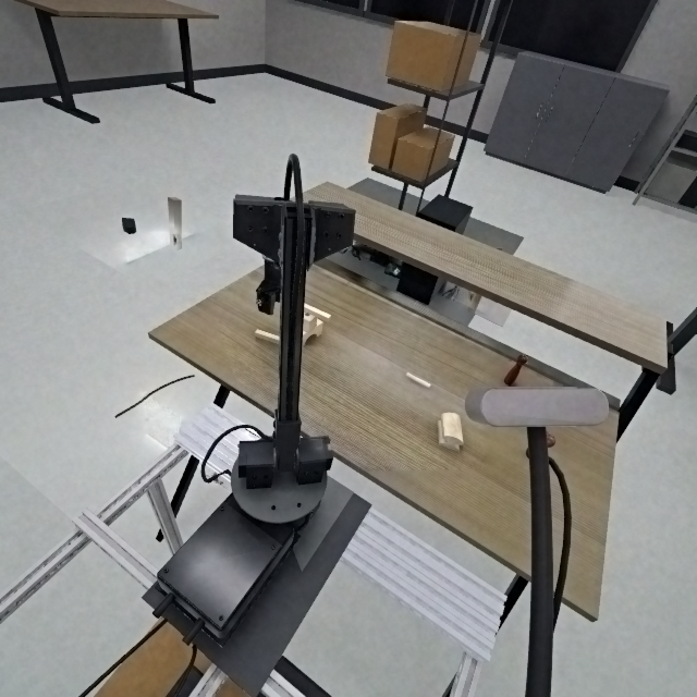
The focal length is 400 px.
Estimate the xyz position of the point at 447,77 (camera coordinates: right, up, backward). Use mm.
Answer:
(429, 1178, -1757)

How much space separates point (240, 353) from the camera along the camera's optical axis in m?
0.732

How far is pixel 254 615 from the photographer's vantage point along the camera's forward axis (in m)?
0.451

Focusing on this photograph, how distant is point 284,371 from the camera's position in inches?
15.29

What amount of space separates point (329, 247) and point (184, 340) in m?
0.472

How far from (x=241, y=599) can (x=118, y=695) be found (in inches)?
26.09

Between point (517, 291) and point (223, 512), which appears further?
point (517, 291)

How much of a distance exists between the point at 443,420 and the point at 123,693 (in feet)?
2.698

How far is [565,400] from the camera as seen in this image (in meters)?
0.262

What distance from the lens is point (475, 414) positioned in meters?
0.262

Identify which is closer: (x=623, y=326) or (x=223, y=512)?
(x=223, y=512)

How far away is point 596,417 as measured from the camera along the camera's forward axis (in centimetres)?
26.4

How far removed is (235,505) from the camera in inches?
18.59

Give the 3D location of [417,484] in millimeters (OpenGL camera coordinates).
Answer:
(102, -200, -596)

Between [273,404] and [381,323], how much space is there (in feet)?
1.010

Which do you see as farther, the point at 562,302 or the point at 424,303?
the point at 424,303

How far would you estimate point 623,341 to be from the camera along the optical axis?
706 mm
